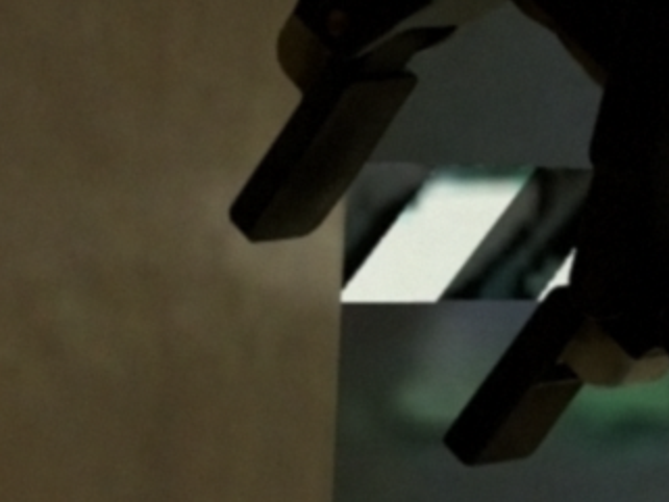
Relative to the camera, is point column 46, row 40 farther off than point column 192, row 265? True or false? Answer: false
Distance of point column 271, row 403 from the lens? Roughly is fine. Answer: about 174 cm
Compute the depth of point column 1, row 209 in camera coordinates. Roughly is fine. Answer: about 133 cm
For my depth test, please say which of point column 90, row 267 and point column 555, row 365 is the farther object. Answer: point column 90, row 267
At what distance from the camera does point column 232, row 367 appear? Roughly is fine. Answer: about 167 cm
If you stretched a string from point column 90, row 267 straight to point column 555, row 365, how long would it be? Roughly is fine. Answer: about 56 cm
